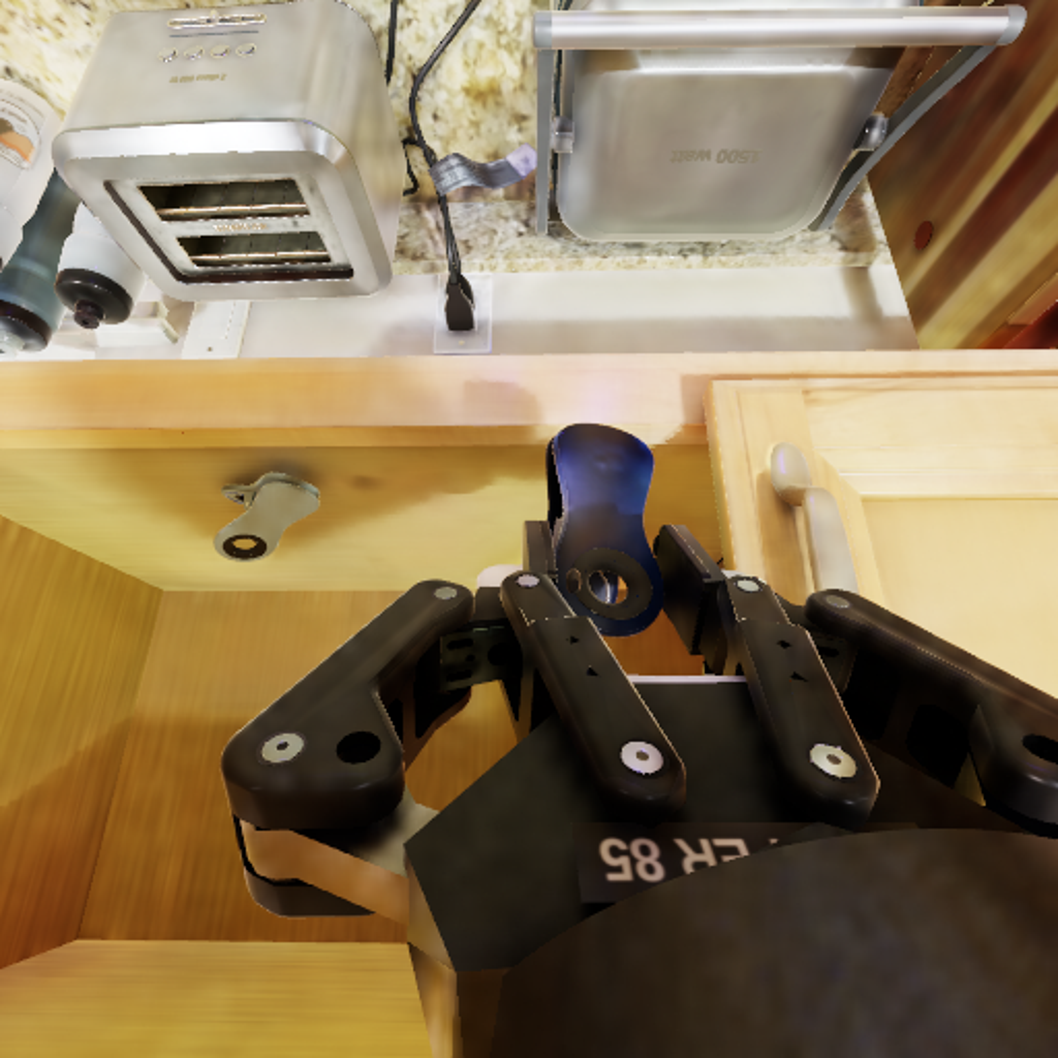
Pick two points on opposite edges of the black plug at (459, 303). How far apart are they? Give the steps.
Physical size ≈ 5.3 cm
Opposite edges: (459, 285), (459, 330)
Apparent size = 330 − 285 = 45 px
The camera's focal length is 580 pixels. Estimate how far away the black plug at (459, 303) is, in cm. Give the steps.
Depth = focal length × physical size / apparent size = 580 × 5.3 / 45 = 68.3 cm
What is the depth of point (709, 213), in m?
0.577
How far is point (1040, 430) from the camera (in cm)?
24.3
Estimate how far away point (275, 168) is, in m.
0.487
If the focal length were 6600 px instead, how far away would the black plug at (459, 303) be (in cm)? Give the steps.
Depth = focal length × physical size / apparent size = 6600 × 5.3 / 45 = 777.3 cm
